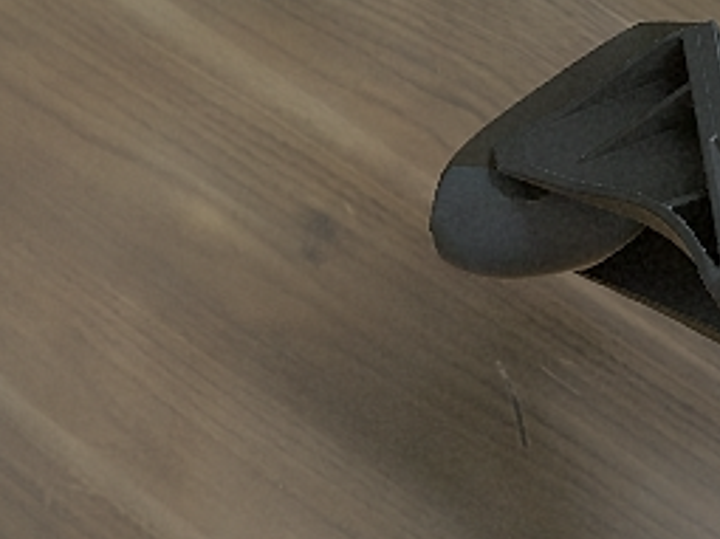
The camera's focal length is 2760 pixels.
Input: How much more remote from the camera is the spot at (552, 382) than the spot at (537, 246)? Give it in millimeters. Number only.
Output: 160
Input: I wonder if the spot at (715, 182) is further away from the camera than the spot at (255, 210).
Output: no
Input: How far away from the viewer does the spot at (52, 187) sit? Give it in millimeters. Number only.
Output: 1130
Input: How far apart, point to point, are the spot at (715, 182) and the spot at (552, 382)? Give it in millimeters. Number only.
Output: 254
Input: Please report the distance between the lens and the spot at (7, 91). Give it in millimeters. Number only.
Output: 1151
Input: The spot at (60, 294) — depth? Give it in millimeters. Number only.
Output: 1109
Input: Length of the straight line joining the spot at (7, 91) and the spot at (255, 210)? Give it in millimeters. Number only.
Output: 121
